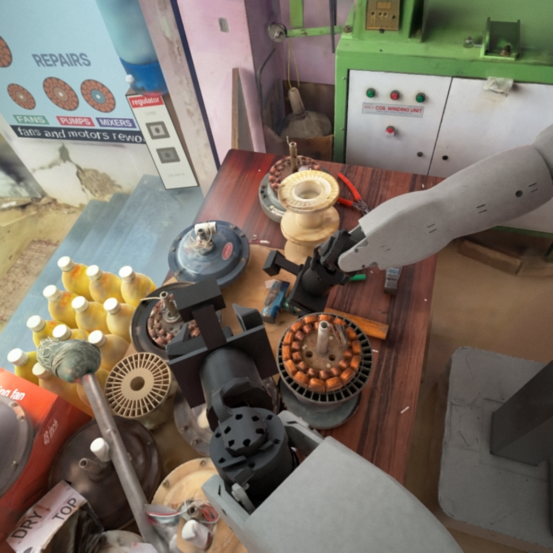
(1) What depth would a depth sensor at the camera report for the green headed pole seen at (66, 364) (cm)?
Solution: about 79.7 centimetres
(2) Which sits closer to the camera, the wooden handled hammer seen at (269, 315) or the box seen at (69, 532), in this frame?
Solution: the box
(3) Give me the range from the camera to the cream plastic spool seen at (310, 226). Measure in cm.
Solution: about 93.4 centimetres
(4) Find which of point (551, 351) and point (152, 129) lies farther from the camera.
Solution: point (152, 129)
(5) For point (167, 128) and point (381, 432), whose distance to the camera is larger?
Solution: point (167, 128)
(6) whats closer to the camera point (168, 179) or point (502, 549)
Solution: point (502, 549)
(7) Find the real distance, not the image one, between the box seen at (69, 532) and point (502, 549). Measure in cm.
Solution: about 124.8 centimetres
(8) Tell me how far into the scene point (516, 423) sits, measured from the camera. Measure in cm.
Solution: about 108.6 centimetres
